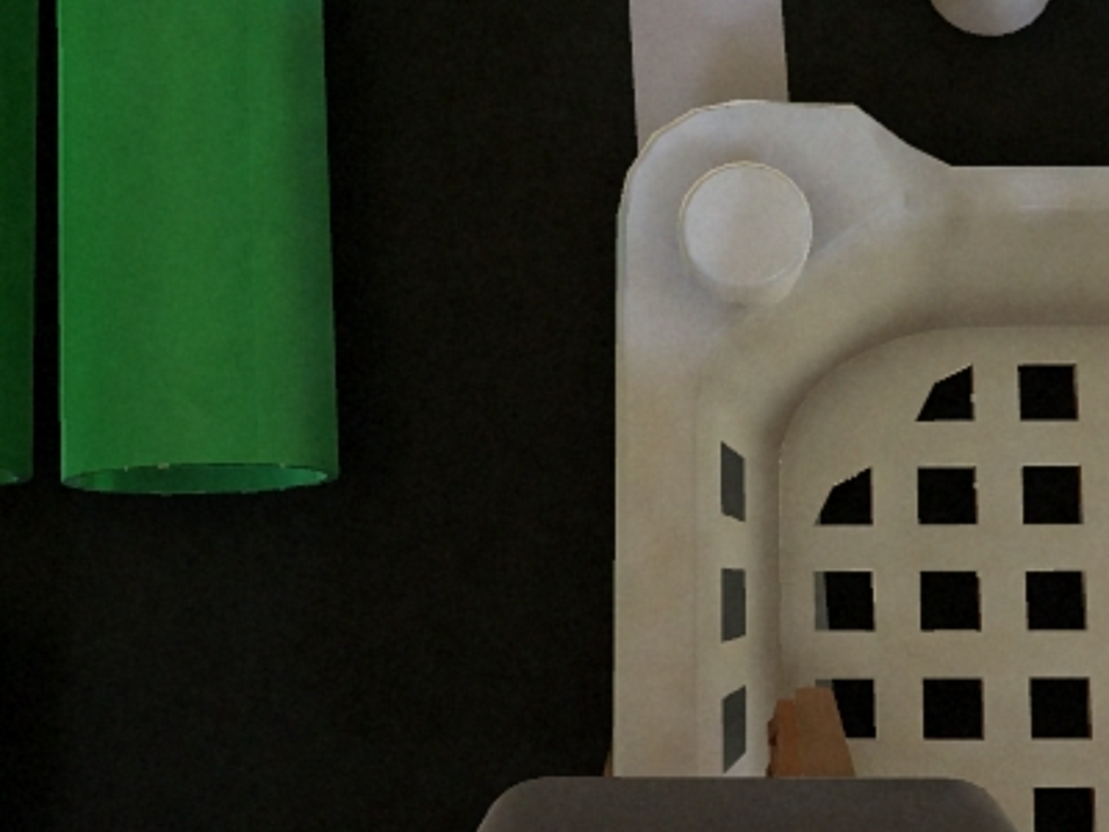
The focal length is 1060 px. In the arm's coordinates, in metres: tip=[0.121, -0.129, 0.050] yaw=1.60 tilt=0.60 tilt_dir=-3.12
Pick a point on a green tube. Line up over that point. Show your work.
Green tube: pixel (237, 67)
Going straight down, the gripper lands at: (725, 716)
Gap right in the image ~ -0.057 m
Gap up in the image ~ 0.077 m
Image right, in the arm's axes = (cos(yaw), sin(yaw)) = (cos(1.60), sin(1.60)) = (-0.029, 1.000)
Image up, in the arm's axes = (-sin(yaw), cos(yaw)) = (-1.000, -0.029)
Move = gap right * image right + gap up * image up = -0.057 * (-0.029, 1.000) + 0.077 * (-1.000, -0.029) = (-0.075, -0.059) m
Target = tip + move = (0.121, -0.129) + (-0.075, -0.059) = (0.046, -0.188) m
Length of the move = sqrt((-0.075)**2 + (-0.059)**2) = 0.095 m
Lined up to begin with (within 0.02 m)? 0.095 >= 0.02, so no
